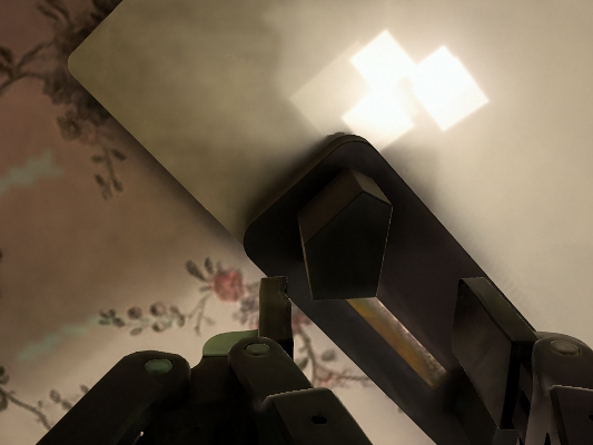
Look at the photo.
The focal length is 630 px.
Quick sanity check: the spot at [481, 183] more than 400 millimeters out from the camera?

Nope

In this image, is the spot at [11, 97] over 390 millimeters away from the camera?

Nope

Tell me how far into the scene the spot at [507, 346] sits, measured from the camera.

133 millimeters

What is the distance between the camera and the spot at [295, 5]?

218 millimeters

What depth does the camera see the spot at [109, 248] at?

248 millimeters

Can you estimate how far the spot at [109, 248] is from the spot at [432, 373]?

137 millimeters

